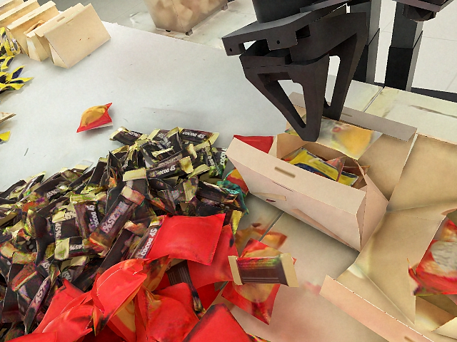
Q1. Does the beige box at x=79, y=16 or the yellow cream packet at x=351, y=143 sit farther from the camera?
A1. The beige box

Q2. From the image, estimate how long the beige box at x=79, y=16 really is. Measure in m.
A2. Around 0.140 meters

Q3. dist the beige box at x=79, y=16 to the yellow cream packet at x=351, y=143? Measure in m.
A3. Around 0.685 meters

